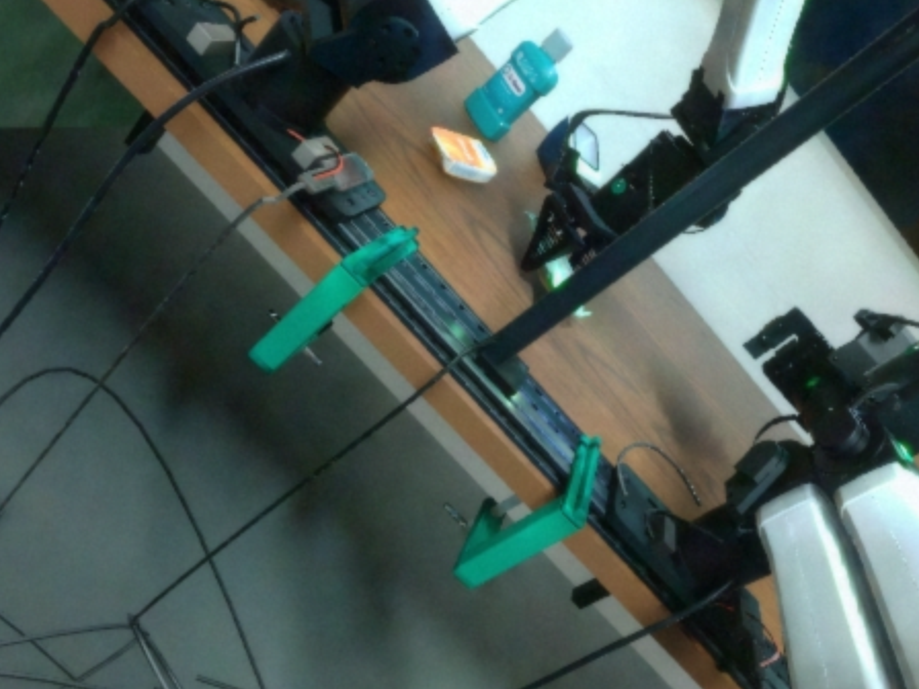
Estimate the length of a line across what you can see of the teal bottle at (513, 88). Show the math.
Real span ≈ 13.8 cm
Edge pixels: (475, 127), (547, 55)
Apparent span = √((547 − 475)² + (127 − 55)²) = 102 px
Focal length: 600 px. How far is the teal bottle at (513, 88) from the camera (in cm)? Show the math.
Distance = focal length × real span ÷ apparent span = 600 × 13.8 ÷ 102 = 81.2 cm
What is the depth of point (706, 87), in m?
0.552
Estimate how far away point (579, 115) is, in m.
0.653
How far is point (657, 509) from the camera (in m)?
0.506
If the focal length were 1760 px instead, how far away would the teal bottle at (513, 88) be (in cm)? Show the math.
Distance = focal length × real span ÷ apparent span = 1760 × 13.8 ÷ 102 = 238.1 cm
